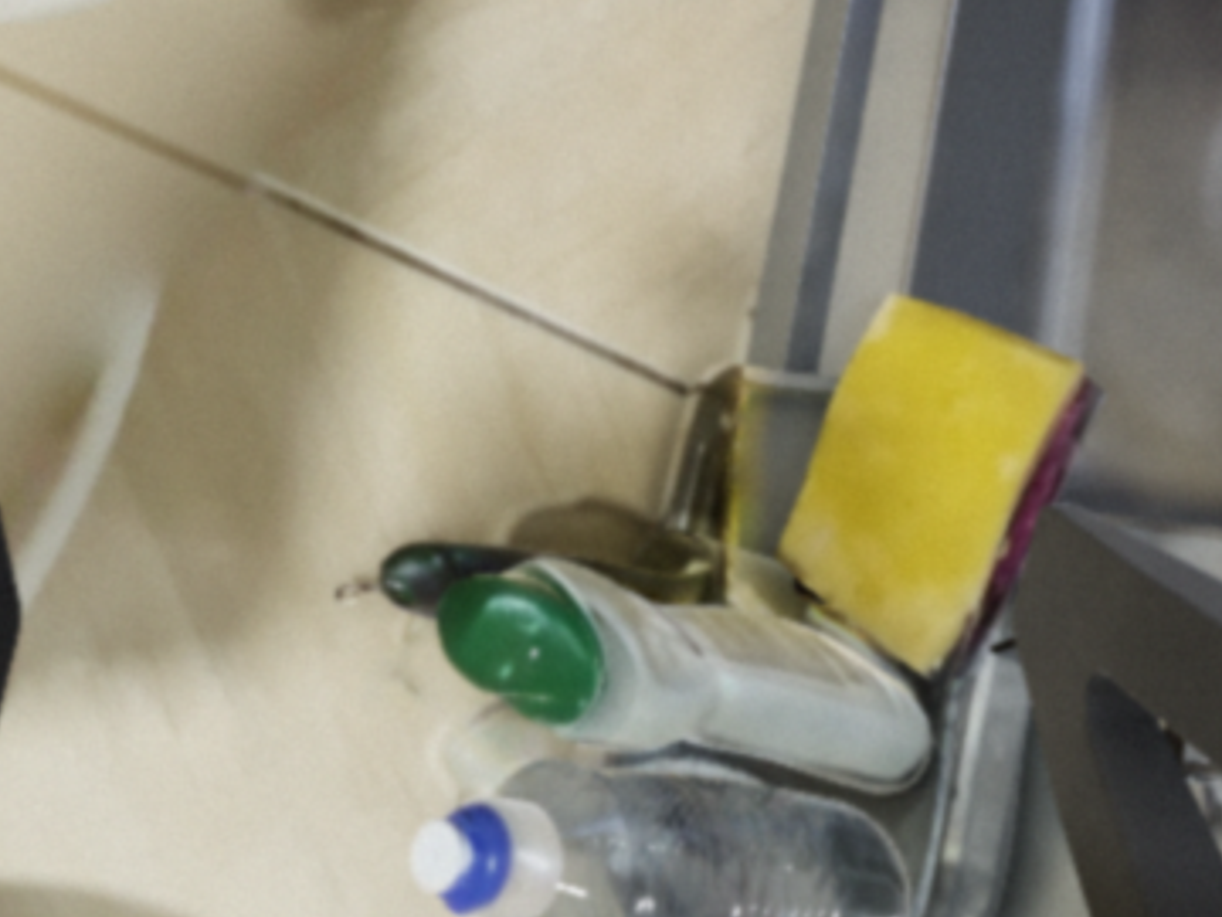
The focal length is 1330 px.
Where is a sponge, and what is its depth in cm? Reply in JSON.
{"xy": [945, 460], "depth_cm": 47.9}
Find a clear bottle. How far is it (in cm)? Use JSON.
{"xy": [697, 908], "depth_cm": 38.6}
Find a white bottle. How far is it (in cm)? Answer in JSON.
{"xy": [707, 677], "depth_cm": 38.7}
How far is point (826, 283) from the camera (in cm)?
63.7
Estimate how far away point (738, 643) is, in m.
0.432
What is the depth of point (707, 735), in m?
0.395
